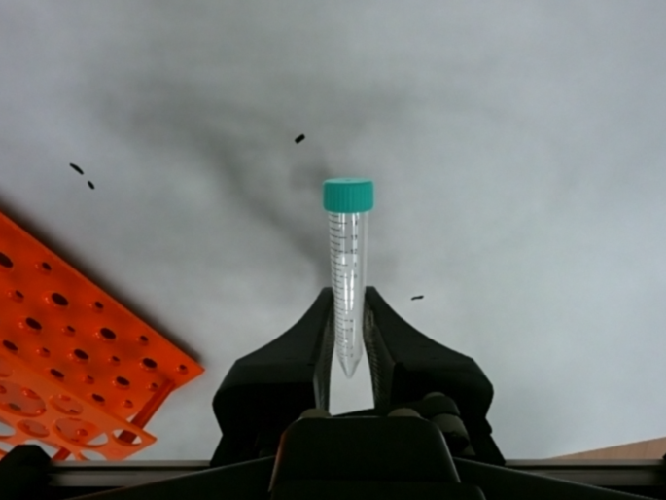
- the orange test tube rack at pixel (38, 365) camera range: 0.179 m.
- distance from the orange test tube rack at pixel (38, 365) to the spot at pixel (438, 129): 0.333 m.
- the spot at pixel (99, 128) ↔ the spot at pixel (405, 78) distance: 0.162 m.
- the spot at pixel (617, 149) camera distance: 0.113 m.
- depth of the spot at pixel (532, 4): 0.096 m.
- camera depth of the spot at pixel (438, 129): 0.115 m.
